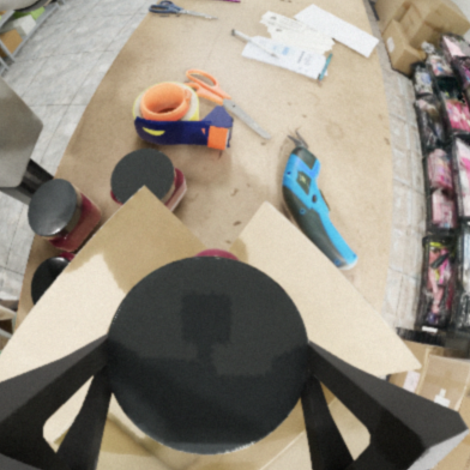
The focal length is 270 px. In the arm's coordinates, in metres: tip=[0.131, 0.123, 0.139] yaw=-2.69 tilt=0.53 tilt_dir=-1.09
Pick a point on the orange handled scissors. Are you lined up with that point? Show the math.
Orange handled scissors: pixel (235, 109)
Where the gripper would land: (208, 332)
Offset right in the image ≈ 0.033 m
Offset up in the image ≈ 0.331 m
Image right, in the arm's axes = (cos(yaw), sin(yaw)) = (cos(-2.69), sin(-2.69)) = (-0.900, -0.436)
Image up, in the arm's axes = (-sin(yaw), cos(yaw)) = (0.436, -0.900)
Move = offset right × image right + offset up × image up = 0.033 × (-0.900, -0.436) + 0.331 × (0.436, -0.900) = (0.115, -0.312) m
New position = tip + move = (0.131, 0.123) + (0.115, -0.312) = (0.246, -0.189) m
Length of the move = √(0.115² + (-0.312)²) = 0.333 m
Lined up (within 0.02 m)? 0.333 ≥ 0.02, so no
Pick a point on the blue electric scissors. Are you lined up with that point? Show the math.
Blue electric scissors: pixel (318, 226)
Where the gripper would land: (208, 332)
Offset right in the image ≈ 0.144 m
Offset up in the image ≈ 0.121 m
Image right, in the arm's axes = (cos(yaw), sin(yaw)) = (cos(-2.69), sin(-2.69)) = (-0.900, -0.436)
Image up, in the arm's axes = (-sin(yaw), cos(yaw)) = (0.436, -0.900)
Move = offset right × image right + offset up × image up = 0.144 × (-0.900, -0.436) + 0.121 × (0.436, -0.900) = (-0.077, -0.172) m
New position = tip + move = (0.131, 0.123) + (-0.077, -0.172) = (0.054, -0.049) m
Length of the move = √((-0.077)² + (-0.172)²) = 0.188 m
Lined up (within 0.02 m)? 0.188 ≥ 0.02, so no
